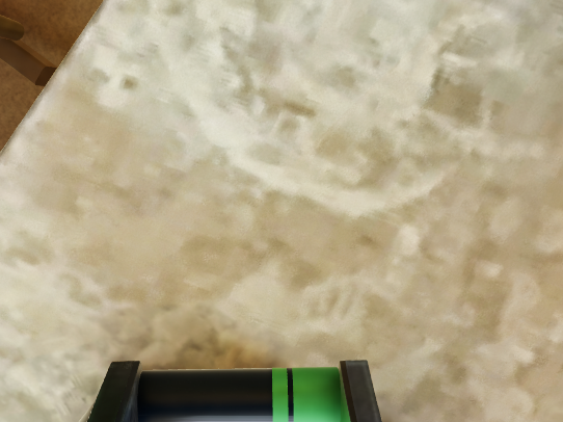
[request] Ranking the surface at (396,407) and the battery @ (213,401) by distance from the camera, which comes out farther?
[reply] the surface at (396,407)
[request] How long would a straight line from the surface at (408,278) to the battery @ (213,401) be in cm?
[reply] 10.9 cm
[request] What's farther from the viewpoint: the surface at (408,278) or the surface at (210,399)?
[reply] the surface at (408,278)
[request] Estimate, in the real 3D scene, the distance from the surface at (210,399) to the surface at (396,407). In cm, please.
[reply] 12.7 cm
